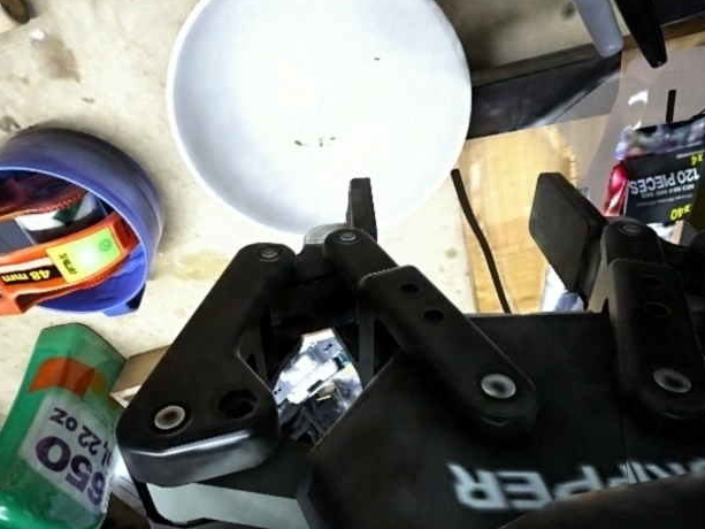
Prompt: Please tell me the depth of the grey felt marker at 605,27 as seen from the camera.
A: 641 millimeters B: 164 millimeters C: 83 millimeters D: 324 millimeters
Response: B

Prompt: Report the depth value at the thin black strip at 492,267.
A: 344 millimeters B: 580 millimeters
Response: A

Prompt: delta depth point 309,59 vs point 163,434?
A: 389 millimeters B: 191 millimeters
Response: B

